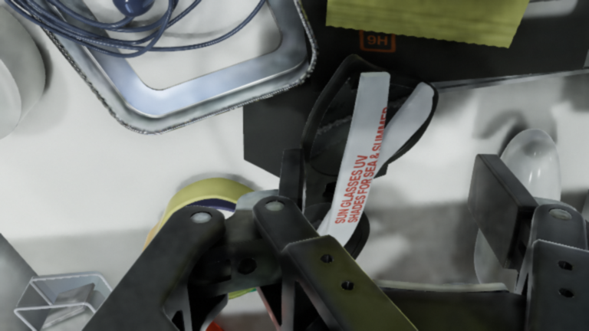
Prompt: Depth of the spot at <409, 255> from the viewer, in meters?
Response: 0.245 m.

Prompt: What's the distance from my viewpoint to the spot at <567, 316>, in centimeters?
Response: 8.3 cm.

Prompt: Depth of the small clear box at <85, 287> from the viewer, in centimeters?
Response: 25.5 cm.

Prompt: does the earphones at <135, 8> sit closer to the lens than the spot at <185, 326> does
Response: No.

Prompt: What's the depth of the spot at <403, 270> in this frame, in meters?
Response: 0.254 m.

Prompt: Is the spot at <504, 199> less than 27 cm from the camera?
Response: Yes.

